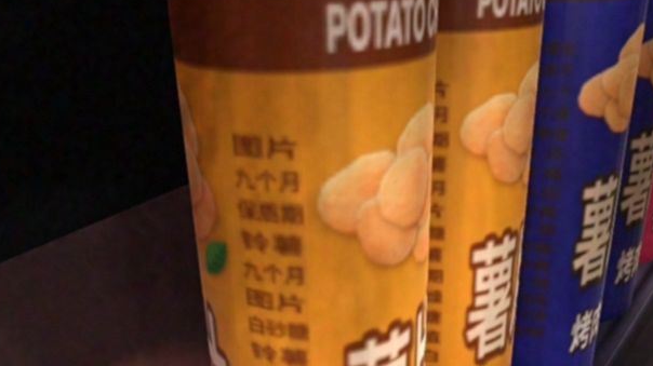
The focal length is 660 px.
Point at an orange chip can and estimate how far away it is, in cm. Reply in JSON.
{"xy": [320, 148], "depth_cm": 15.0}
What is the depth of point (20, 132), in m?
0.449
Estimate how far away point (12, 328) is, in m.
0.383
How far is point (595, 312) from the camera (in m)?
0.301
